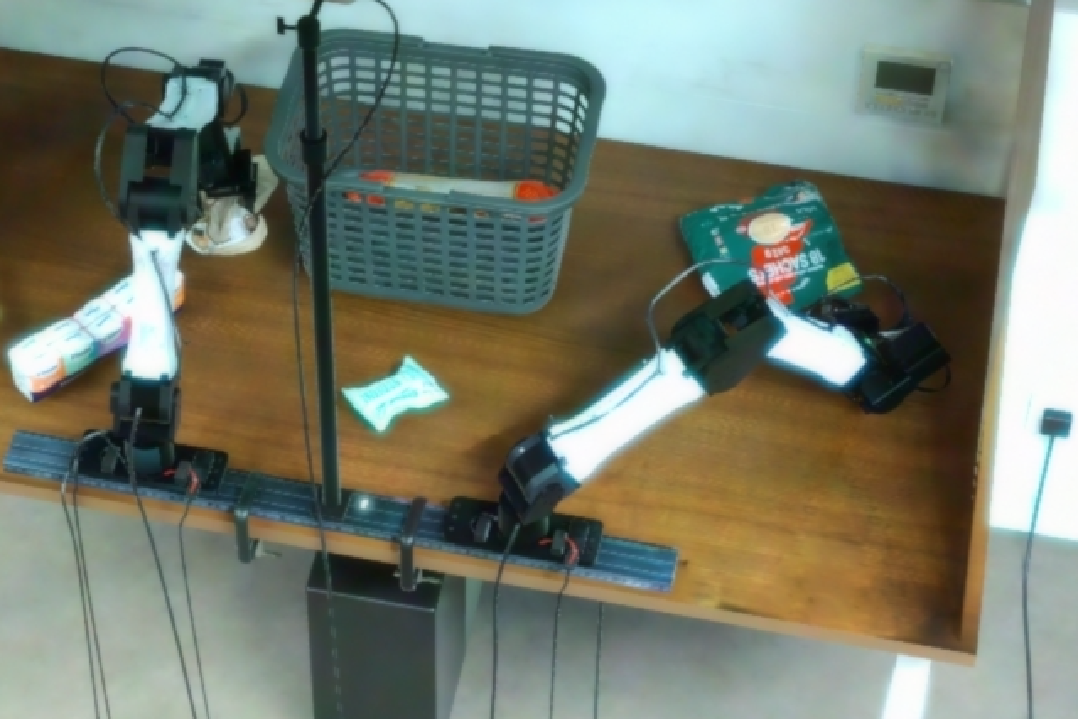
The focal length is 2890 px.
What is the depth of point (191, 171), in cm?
366.9
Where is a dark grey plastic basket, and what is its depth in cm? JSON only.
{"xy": [469, 254], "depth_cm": 391.0}
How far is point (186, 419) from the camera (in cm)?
392.5
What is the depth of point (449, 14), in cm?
416.9
